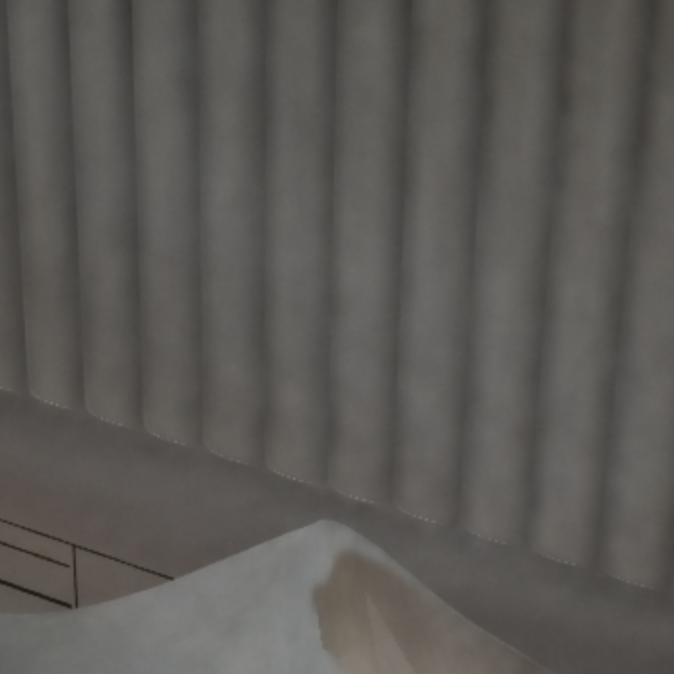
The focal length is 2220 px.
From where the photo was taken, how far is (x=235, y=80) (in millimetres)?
325

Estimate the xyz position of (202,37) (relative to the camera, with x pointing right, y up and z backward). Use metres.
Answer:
(-0.020, 0.044, -0.327)

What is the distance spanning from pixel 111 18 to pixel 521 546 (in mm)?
100

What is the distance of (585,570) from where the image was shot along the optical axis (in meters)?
0.333

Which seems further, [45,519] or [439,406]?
[45,519]

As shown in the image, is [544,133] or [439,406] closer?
[544,133]

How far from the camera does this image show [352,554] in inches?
10.05

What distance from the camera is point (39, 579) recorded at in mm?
384

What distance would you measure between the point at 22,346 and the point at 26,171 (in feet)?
0.110

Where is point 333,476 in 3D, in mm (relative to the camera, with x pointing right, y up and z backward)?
(-1, -22, -349)

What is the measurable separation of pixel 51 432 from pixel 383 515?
0.063m

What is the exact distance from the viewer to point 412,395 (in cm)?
33.3

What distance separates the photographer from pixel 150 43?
330 millimetres

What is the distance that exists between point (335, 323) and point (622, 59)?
0.067 m

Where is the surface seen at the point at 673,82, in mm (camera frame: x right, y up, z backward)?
(44, 33, -291)

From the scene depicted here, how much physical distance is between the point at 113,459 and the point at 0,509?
0.025 m

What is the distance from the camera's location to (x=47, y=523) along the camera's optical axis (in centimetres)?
37.7

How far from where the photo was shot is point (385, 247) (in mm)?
325

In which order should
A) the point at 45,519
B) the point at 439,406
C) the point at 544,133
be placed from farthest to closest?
the point at 45,519 → the point at 439,406 → the point at 544,133

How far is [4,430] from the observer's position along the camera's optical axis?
0.379 m

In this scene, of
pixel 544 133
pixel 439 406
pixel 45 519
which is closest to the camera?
pixel 544 133

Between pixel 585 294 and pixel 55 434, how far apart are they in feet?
0.350
